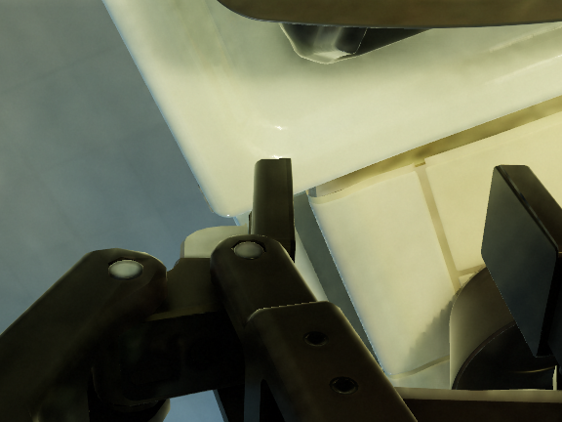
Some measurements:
Can you tell how far point x=530, y=50 is from the camera? Answer: about 10.8 inches
Given point x=548, y=316 and point x=99, y=146, return the one closer to the camera. Answer: point x=548, y=316
How far back from the lens is point x=121, y=101? Answer: about 50.8 inches
What distance is point x=203, y=311 from the camera at? Answer: about 4.7 inches
Can you measure point x=530, y=50 to point x=99, y=146? Answer: about 44.5 inches
Say the depth of point x=180, y=400. Answer: about 66.9 inches
